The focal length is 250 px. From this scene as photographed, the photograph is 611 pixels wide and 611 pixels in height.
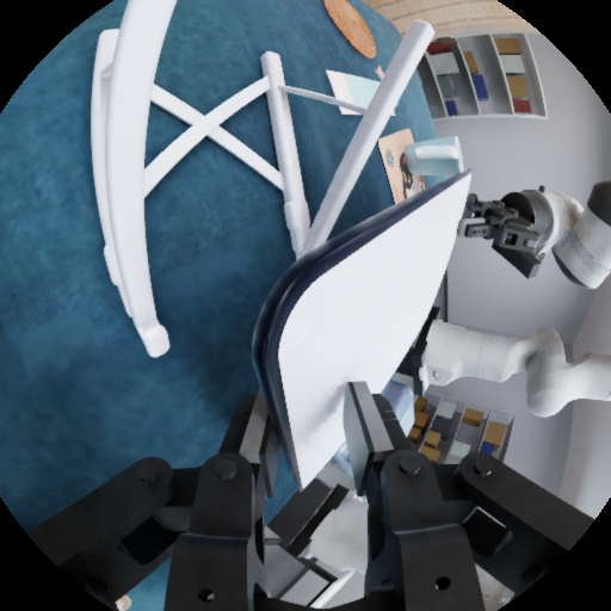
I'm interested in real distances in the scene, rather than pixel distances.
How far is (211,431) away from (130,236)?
0.536 feet

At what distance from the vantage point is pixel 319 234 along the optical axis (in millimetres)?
186

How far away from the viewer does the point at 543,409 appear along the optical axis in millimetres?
311

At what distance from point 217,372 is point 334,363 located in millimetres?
135

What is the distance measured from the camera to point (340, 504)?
349mm

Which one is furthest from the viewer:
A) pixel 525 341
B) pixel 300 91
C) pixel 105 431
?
pixel 525 341

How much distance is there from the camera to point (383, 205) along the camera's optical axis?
1.095ft

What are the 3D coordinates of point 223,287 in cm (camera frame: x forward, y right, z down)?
(17.0, -5.8, -1.3)

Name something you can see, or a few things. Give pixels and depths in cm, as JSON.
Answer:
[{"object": "white whiteboard", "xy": [392, 283], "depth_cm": 8.0}, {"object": "light blue cup", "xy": [434, 161], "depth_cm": 34.2}, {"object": "white foldable stand", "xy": [122, 190], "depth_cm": 5.9}, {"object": "brown woven round coaster", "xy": [359, 41], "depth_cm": 23.3}]

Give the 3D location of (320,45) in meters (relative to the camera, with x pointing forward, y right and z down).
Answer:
(0.188, 0.019, -0.325)

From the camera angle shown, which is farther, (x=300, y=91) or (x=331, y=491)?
(x=331, y=491)

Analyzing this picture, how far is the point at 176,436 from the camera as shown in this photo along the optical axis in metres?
0.15

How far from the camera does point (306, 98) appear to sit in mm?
192

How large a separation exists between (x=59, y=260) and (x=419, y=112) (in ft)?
2.42

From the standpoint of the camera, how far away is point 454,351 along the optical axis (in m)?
0.51

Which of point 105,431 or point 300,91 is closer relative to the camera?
point 105,431

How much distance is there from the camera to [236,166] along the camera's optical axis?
6.26 inches

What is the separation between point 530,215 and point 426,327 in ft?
1.32
